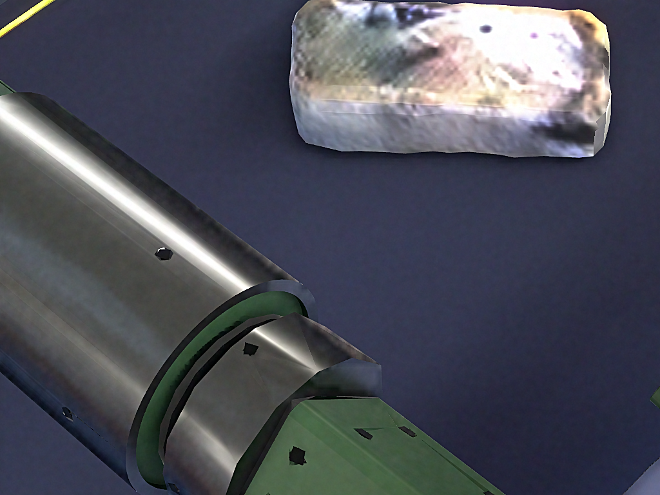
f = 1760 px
the small off-white block @ 547,84 range from camera: 0.68m
sensor-to-point at 270,318 distance: 0.39m
the point at 352,446 depth (from camera): 0.36m
d(the point at 260,66, the small off-white block @ 547,84): 0.13m
depth of the point at 136,164: 0.42m
the point at 36,447 distance from viewpoint: 0.67m
camera depth of the point at 260,66: 0.73m
camera range to the point at 67,385: 0.39m
